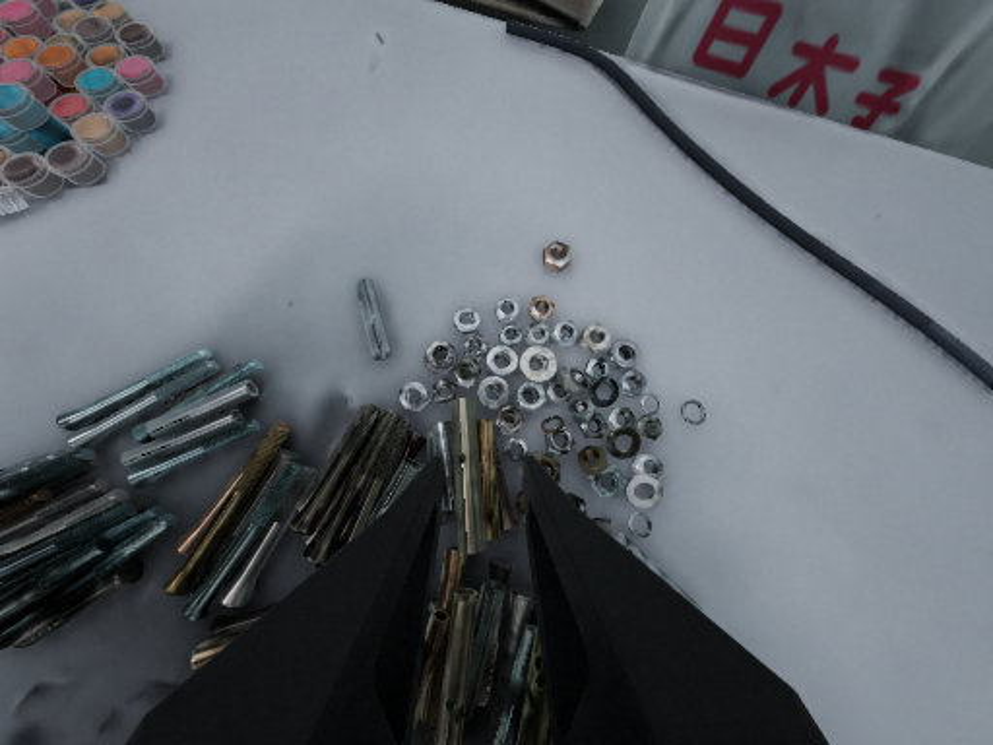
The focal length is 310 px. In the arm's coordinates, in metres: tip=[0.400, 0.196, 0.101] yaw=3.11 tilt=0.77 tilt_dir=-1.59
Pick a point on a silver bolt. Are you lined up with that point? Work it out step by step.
Silver bolt: pixel (76, 441)
Where the gripper would land if it went straight down: (484, 466)
Offset right in the picture ≈ -0.193 m
Offset up in the picture ≈ 0.013 m
Picture right, in the arm's axes = (cos(yaw), sin(yaw)) = (cos(3.11), sin(3.11)) = (-1.000, 0.032)
Picture up, in the arm's axes = (-sin(yaw), cos(yaw)) = (-0.032, -1.000)
Move = offset right × picture right + offset up × picture up = -0.193 × (-1.000, 0.032) + 0.013 × (-0.032, -1.000) = (0.193, -0.019) m
New position = tip + move = (0.400, 0.196) + (0.193, -0.019) = (0.593, 0.177) m
Distance to move = √(0.193² + (-0.019)²) = 0.194 m
Lined up (within 0.02 m)? 0.194 ≥ 0.02, so no
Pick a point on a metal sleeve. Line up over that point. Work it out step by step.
Metal sleeve: pixel (472, 491)
Where the gripper would land if it went straight down: (484, 466)
Offset right in the picture ≈ -0.006 m
Offset up in the picture ≈ -0.010 m
Picture right, in the arm's axes = (cos(yaw), sin(yaw)) = (cos(3.11), sin(3.11)) = (-1.000, 0.032)
Picture up, in the arm's axes = (-sin(yaw), cos(yaw)) = (-0.032, -1.000)
Move = offset right × picture right + offset up × picture up = -0.006 × (-1.000, 0.032) + (-0.010) × (-0.032, -1.000) = (0.006, 0.010) m
New position = tip + move = (0.400, 0.196) + (0.006, 0.010) = (0.406, 0.206) m
Distance to move = √(0.006² + 0.010²) = 0.012 m
Already lined up (within 0.02 m)? 0.012 < 0.02, so yes
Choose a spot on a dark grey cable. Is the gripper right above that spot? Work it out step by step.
Dark grey cable: pixel (813, 249)
Where the gripper would land if it went straight down: (484, 466)
Offset right in the picture ≈ 0.206 m
Offset up in the picture ≈ 0.130 m
Picture right, in the arm's axes = (cos(yaw), sin(yaw)) = (cos(3.11), sin(3.11)) = (-1.000, 0.032)
Picture up, in the arm's axes = (-sin(yaw), cos(yaw)) = (-0.032, -1.000)
Move = offset right × picture right + offset up × picture up = 0.206 × (-1.000, 0.032) + 0.130 × (-0.032, -1.000) = (-0.210, -0.123) m
New position = tip + move = (0.400, 0.196) + (-0.210, -0.123) = (0.190, 0.073) m
Distance to move = √((-0.210)² + (-0.123)²) = 0.243 m
Lined up (within 0.02 m)? 0.243 ≥ 0.02, so no
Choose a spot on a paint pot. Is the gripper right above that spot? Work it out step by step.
Paint pot: pixel (41, 125)
Where the gripper would land if it went straight down: (484, 466)
Offset right in the picture ≈ -0.263 m
Offset up in the picture ≈ 0.197 m
Picture right, in the arm's axes = (cos(yaw), sin(yaw)) = (cos(3.11), sin(3.11)) = (-1.000, 0.032)
Picture up, in the arm's axes = (-sin(yaw), cos(yaw)) = (-0.032, -1.000)
Move = offset right × picture right + offset up × picture up = -0.263 × (-1.000, 0.032) + 0.197 × (-0.032, -1.000) = (0.257, -0.205) m
New position = tip + move = (0.400, 0.196) + (0.257, -0.205) = (0.657, -0.009) m
Distance to move = √(0.257² + (-0.205)²) = 0.329 m
Lined up (within 0.02 m)? 0.329 ≥ 0.02, so no
